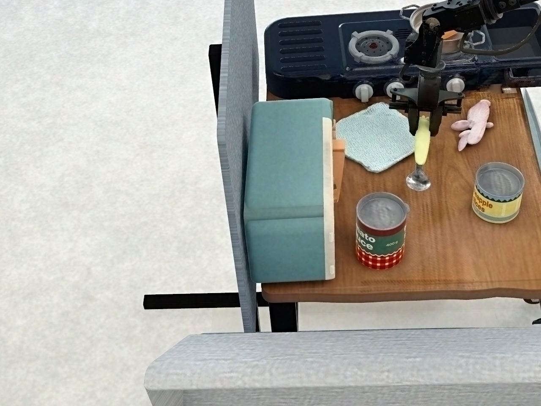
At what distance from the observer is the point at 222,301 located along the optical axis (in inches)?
81.25

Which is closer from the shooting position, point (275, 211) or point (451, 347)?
point (451, 347)

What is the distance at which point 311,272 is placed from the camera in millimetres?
1144

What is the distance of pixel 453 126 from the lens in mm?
1358

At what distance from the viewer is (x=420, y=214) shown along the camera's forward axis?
4.106 feet

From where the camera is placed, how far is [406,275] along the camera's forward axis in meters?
1.180

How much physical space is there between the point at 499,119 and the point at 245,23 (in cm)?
41.3

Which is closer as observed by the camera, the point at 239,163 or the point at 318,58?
the point at 239,163

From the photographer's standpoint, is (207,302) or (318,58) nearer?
(318,58)

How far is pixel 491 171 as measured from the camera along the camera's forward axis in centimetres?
123.4

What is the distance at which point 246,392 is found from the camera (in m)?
1.058

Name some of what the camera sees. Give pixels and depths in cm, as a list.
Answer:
- pink plush toy [480,115]: 135.1 cm
- tomato sauce can [384,209]: 116.1 cm
- spoon [421,184]: 123.4 cm

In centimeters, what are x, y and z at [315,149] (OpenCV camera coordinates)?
(5.6, -6.7, 113.4)

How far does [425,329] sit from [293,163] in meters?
0.259

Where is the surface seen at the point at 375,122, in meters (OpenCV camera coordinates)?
(0.162, -0.124, 1.378)

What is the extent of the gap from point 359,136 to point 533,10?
395 mm

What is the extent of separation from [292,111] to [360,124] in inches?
8.64

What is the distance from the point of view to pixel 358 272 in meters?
1.188
